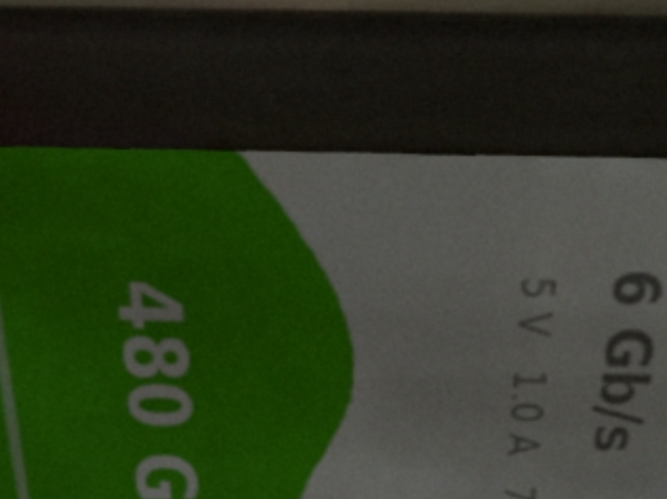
What's the camera depth reading for the point at (213,7)? Answer in a sentence. It's 0.086 metres away.
What's the camera depth reading for the point at (24,369)? Answer in a sentence. It's 0.100 metres away.
What's the camera depth reading for the point at (375,57)? Answer in a sentence. It's 0.086 metres away.
What's the camera depth reading for the point at (55,62)? Answer in a sentence. It's 0.087 metres away.
What's the camera depth reading for the point at (150,428)? Answer in a sentence. It's 0.103 metres away.
What's the camera depth reading for the point at (253,66)? Answer in a sentence. It's 0.087 metres away.
what depth is the point at (62,445) at
Answer in a sentence. The depth is 0.104 metres.
